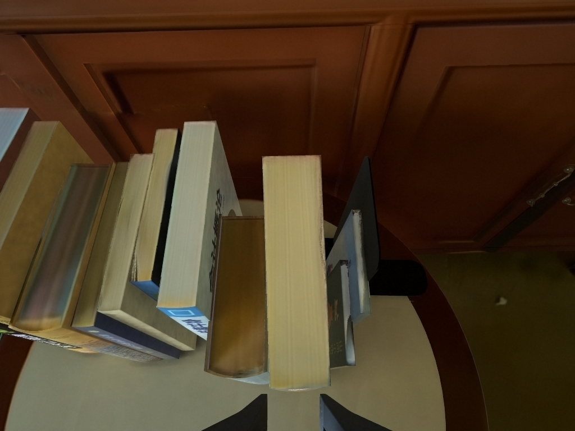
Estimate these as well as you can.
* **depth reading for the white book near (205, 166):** 11.0 inches
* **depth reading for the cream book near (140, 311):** 10.7 inches
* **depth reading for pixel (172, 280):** 9.1 inches
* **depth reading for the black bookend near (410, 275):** 18.5 inches
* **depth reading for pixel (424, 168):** 21.6 inches
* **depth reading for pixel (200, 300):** 9.3 inches
